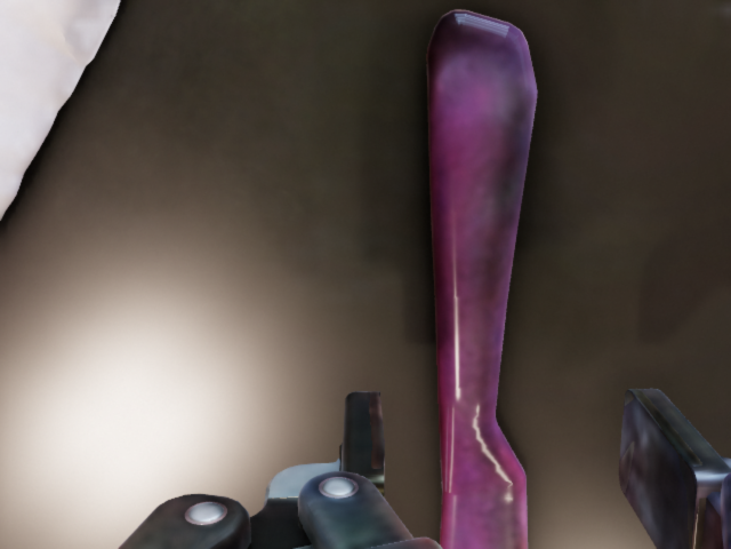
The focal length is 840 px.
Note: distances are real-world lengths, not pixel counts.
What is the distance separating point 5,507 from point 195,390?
5.9cm

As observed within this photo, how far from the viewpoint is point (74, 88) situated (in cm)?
18.5

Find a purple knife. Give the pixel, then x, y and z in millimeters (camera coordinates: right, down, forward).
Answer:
(484,50), at (25, -47, 176)

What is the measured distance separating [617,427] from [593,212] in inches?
2.14

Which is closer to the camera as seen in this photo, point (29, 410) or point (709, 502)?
point (709, 502)

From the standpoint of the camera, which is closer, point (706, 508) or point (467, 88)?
point (706, 508)

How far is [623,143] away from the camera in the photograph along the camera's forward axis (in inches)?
7.41

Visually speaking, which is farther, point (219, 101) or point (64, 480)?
point (64, 480)

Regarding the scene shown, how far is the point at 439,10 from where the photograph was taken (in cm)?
18.1

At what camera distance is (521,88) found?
0.178 metres

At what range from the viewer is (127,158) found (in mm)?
189

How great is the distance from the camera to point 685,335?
0.200 metres

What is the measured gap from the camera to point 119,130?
187 millimetres

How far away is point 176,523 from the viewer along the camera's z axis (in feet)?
0.371

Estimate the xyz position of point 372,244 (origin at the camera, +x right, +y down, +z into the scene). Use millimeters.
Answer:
(2, -7, 194)

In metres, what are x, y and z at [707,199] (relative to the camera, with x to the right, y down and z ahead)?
(0.078, -0.017, 0.191)

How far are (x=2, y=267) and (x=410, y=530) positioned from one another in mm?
118

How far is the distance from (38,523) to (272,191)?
4.12 inches
